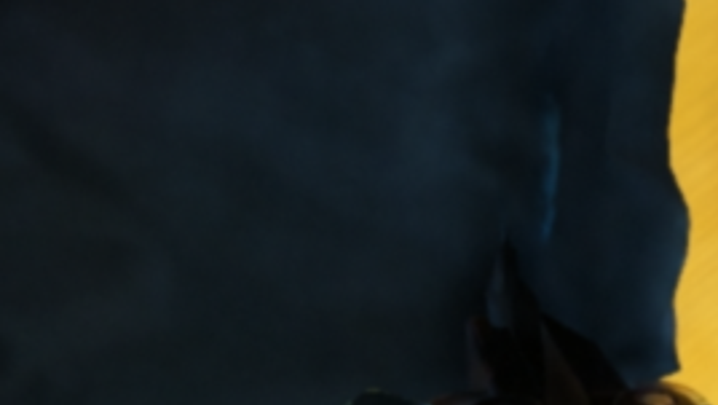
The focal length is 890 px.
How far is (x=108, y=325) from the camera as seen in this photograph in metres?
0.188

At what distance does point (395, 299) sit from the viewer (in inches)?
7.00

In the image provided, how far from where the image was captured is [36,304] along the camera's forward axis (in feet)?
0.619

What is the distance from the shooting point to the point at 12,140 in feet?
0.589

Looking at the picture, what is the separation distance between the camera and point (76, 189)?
0.591 ft

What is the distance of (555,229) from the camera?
0.509 ft

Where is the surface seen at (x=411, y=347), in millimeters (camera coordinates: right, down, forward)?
(11, 30, 179)

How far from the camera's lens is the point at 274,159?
0.174m

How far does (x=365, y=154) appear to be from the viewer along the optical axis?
6.76 inches

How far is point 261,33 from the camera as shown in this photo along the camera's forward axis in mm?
169
